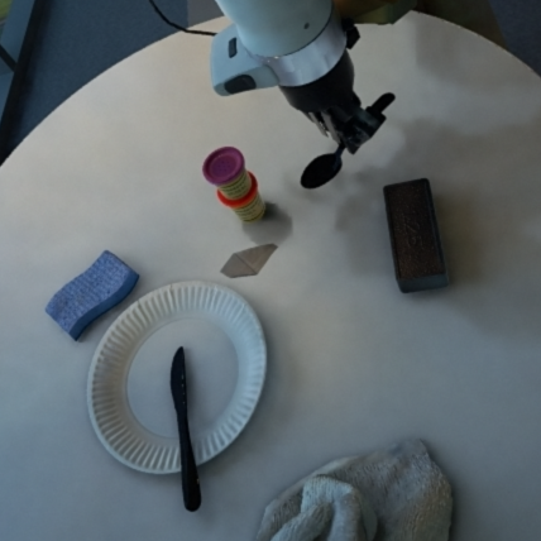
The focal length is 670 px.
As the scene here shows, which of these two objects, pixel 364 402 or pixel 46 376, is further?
pixel 46 376

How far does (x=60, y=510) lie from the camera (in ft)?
2.48

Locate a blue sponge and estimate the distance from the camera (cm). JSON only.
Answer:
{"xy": [113, 272], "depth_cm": 85.6}

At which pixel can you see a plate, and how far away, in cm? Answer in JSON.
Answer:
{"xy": [127, 370], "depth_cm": 80.4}

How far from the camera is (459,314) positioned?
716 mm

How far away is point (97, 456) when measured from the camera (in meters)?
0.77

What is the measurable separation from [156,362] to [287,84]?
1.209 ft

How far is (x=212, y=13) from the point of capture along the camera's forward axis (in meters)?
1.39

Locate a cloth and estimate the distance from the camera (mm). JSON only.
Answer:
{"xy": [379, 535], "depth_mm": 622}

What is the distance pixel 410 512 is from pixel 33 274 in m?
0.59

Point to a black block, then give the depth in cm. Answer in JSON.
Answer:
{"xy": [406, 240], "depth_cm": 73.8}

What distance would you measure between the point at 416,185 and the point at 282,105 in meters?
0.25

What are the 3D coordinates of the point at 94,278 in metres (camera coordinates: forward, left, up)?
(0.862, 0.228, -0.011)

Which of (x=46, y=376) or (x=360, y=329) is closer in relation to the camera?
(x=360, y=329)

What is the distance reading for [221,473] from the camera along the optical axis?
2.353 ft

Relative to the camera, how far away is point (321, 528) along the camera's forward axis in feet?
1.94

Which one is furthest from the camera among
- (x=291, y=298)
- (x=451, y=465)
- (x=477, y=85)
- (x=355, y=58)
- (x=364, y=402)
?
(x=355, y=58)

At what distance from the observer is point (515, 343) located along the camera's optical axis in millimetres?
686

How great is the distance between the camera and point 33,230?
0.96 meters

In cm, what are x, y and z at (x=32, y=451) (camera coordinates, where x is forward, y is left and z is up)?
(79.8, 28.2, -21.4)

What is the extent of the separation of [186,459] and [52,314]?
10.88 inches
